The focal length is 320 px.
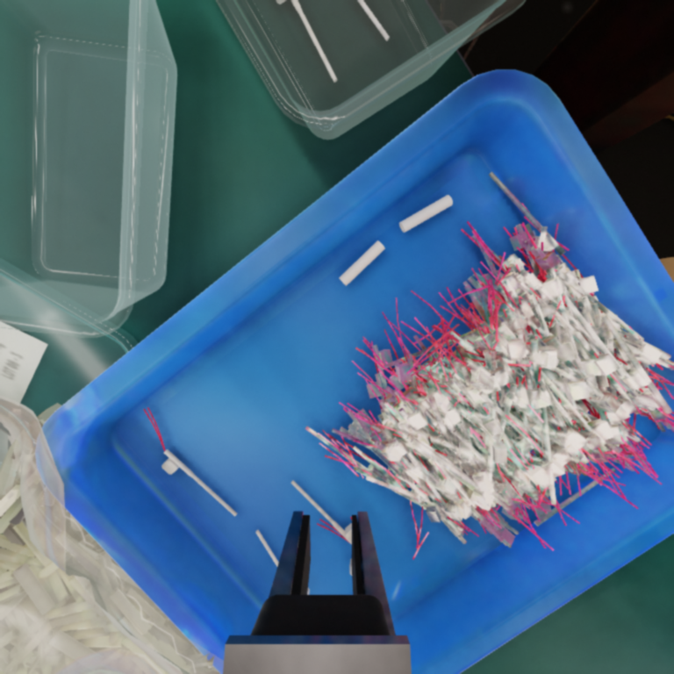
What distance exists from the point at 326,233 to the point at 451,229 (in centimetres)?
7.9

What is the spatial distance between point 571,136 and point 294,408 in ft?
0.66

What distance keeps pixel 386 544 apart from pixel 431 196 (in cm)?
22.4

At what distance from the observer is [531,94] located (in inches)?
5.77

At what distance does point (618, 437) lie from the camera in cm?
15.6

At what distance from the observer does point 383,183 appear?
152mm

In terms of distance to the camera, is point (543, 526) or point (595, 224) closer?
point (595, 224)

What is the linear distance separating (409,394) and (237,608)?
177mm

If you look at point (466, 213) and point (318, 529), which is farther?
point (318, 529)

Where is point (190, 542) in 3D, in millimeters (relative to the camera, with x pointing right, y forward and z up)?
(-92, 200, -130)

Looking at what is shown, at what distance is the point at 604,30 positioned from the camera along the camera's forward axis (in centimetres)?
38.7

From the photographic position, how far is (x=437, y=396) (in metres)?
0.16

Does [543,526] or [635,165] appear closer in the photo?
[543,526]

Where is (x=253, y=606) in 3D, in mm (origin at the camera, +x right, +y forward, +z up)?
(-55, 208, -177)

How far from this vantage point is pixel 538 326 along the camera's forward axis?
0.16 metres

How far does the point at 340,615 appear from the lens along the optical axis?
56mm

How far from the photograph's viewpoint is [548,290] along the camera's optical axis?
0.523 feet
